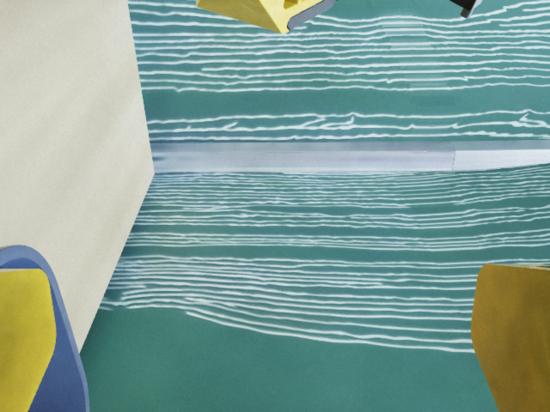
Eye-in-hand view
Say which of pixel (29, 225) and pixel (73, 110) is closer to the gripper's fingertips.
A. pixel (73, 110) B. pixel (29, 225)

B.

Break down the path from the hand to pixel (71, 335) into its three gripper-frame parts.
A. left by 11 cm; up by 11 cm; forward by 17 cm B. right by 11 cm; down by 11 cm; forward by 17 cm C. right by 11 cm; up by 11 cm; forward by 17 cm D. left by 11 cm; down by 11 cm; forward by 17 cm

D.

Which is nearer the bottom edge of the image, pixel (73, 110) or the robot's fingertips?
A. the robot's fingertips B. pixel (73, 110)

A.

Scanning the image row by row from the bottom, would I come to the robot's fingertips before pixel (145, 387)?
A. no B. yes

A.

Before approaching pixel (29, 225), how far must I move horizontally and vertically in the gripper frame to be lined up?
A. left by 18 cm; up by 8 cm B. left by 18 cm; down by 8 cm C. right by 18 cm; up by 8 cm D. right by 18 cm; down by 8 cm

B.

